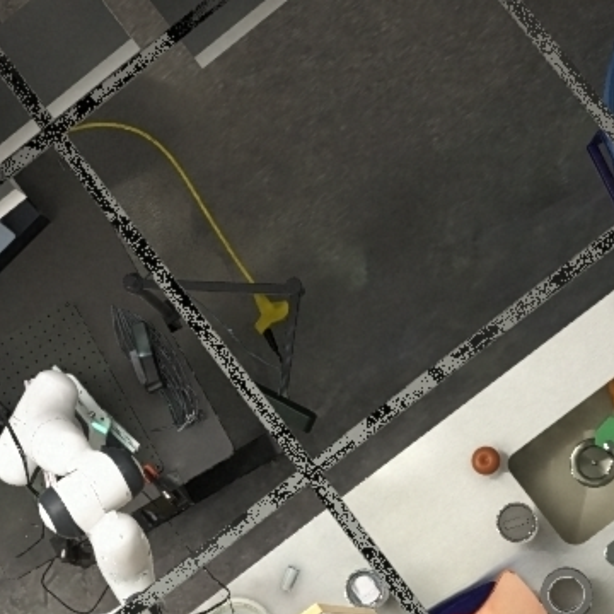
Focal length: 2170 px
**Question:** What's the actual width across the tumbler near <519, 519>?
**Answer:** roughly 0.09 m

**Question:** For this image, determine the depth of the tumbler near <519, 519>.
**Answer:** roughly 4.66 m

